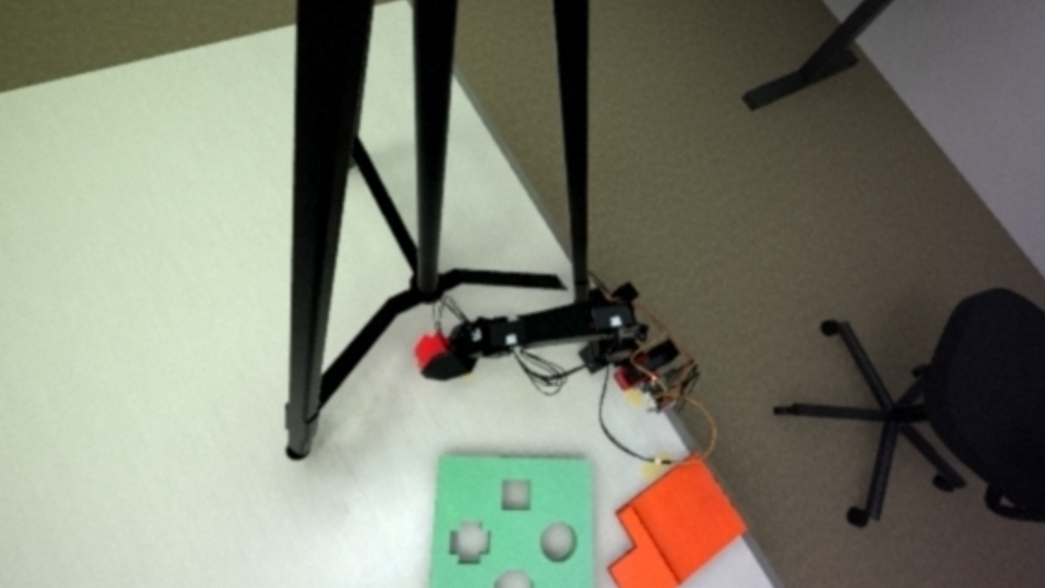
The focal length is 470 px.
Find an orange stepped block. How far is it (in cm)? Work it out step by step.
Pixel: (670, 533)
Edges: (636, 495), (694, 573)
Span in the image = √((694 - 636)² + (573 - 495)²) = 97 px
True span ≈ 10.8 cm
Distance = focal length · true span / span in the image = 470 · 10.8 / 97 = 52.3 cm
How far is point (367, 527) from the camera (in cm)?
49.8
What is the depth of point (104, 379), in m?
0.485
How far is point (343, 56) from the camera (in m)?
0.162
